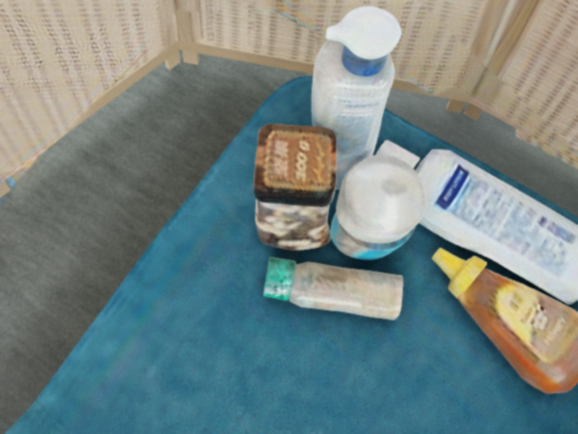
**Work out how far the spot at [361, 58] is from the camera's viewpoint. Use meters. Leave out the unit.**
0.477

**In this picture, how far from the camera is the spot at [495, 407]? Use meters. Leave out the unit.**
0.571

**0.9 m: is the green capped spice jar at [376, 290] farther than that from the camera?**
No.

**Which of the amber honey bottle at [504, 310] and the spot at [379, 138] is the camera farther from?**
spot at [379, 138]

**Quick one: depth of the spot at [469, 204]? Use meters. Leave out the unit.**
0.597

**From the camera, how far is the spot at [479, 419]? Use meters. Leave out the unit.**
0.566

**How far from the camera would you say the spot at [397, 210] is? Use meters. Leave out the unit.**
0.548

